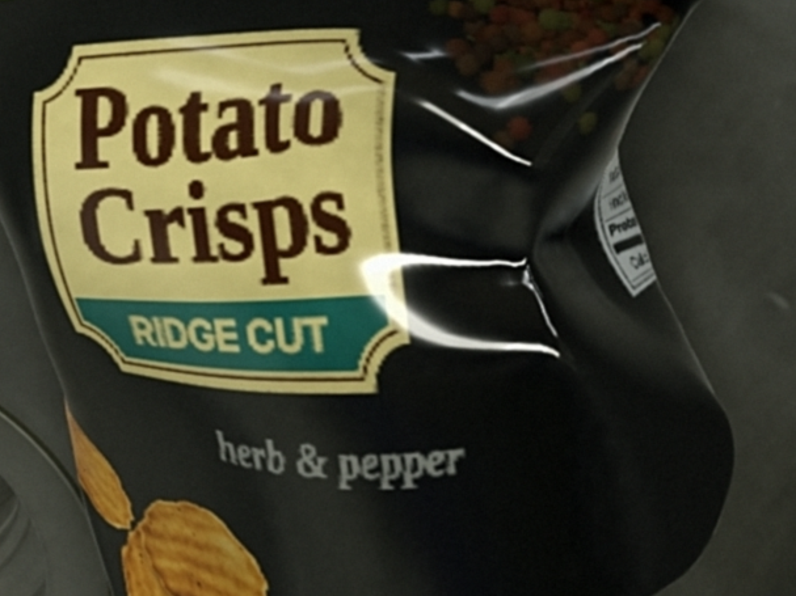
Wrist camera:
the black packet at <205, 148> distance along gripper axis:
3.8 inches.
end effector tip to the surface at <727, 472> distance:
4.6 inches.
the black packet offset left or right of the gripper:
Left 2.2 inches.
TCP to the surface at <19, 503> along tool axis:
7.5 inches.
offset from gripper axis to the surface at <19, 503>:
Left 4.9 inches, down 4.5 inches.
